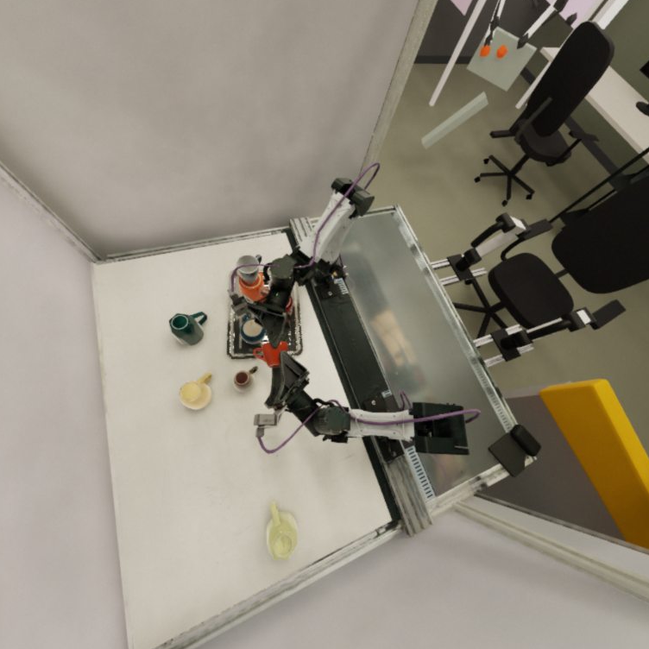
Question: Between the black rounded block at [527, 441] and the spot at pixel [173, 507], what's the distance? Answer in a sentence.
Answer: The distance from the black rounded block at [527, 441] to the spot at pixel [173, 507] is 45.6 inches.

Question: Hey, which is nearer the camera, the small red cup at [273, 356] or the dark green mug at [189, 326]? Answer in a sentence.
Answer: For the small red cup at [273, 356] versus the dark green mug at [189, 326], closer to the camera is the small red cup.

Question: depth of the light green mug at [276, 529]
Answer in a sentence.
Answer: In this image, the depth of the light green mug at [276, 529] is roughly 25.5 inches.

